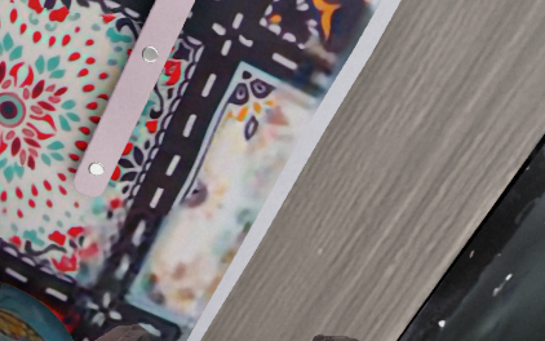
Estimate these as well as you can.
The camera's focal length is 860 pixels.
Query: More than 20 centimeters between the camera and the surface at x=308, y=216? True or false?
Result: True
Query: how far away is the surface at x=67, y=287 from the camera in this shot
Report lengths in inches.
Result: 12.8 inches
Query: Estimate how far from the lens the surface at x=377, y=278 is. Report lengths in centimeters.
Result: 33.4 centimeters
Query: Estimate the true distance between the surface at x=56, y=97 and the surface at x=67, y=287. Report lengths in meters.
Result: 0.075 meters
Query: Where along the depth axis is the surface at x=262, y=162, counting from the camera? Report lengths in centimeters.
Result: 31.3 centimeters
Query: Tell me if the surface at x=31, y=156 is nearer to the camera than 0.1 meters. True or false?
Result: False
